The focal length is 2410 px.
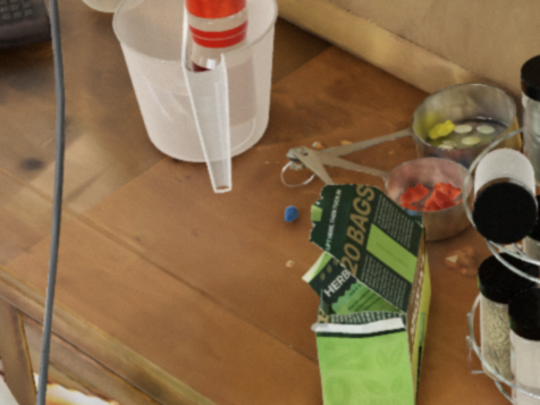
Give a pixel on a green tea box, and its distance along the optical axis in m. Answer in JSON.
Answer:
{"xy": [370, 366], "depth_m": 1.754}

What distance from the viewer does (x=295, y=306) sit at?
1.887m

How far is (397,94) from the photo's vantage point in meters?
2.088

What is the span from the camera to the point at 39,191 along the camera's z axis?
202.6 cm

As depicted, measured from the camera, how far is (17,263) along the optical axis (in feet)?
6.418

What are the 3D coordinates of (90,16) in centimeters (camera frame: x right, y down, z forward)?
(-16.5, -17.1, 221.9)

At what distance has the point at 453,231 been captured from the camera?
193.1 cm

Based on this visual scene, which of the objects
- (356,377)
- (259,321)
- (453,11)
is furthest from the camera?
(453,11)

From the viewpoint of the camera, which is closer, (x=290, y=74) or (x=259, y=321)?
(x=259, y=321)

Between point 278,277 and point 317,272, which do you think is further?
point 278,277

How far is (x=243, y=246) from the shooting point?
1949 millimetres

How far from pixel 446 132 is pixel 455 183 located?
0.220ft

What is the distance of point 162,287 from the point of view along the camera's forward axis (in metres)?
1.918

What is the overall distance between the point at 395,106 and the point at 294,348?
31.1 centimetres

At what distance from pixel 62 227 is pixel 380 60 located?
32.9 centimetres

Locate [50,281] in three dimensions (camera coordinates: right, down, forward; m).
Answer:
(-0.123, 0.044, 1.348)

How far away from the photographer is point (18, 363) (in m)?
2.130

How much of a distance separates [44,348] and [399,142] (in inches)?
28.91
